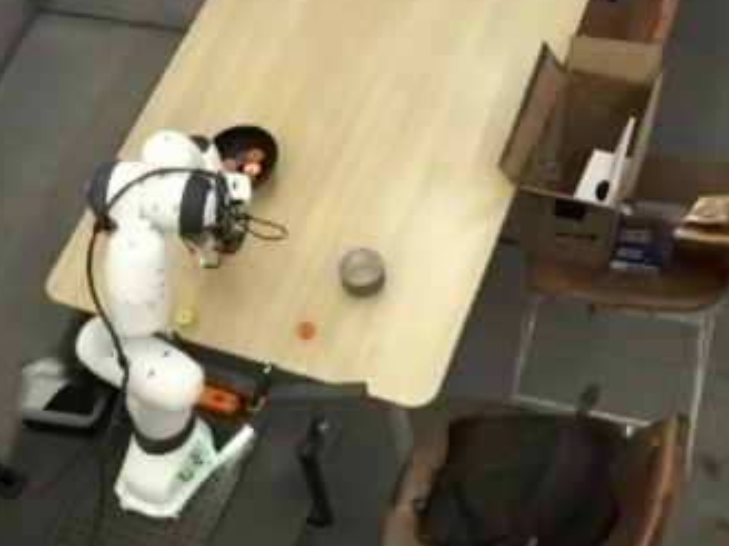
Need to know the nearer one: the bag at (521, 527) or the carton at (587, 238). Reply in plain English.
Of the bag at (521, 527) and the carton at (587, 238), nearest the camera position is the bag.
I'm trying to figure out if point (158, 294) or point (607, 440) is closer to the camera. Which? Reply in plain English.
Depth-wise, of point (158, 294) and point (607, 440), the nearer is point (158, 294).
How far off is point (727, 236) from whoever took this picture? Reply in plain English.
The depth of point (727, 236) is 2.82 meters.
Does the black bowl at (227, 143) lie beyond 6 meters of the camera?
No
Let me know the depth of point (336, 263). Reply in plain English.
The camera depth at point (336, 263) is 2.82 meters.
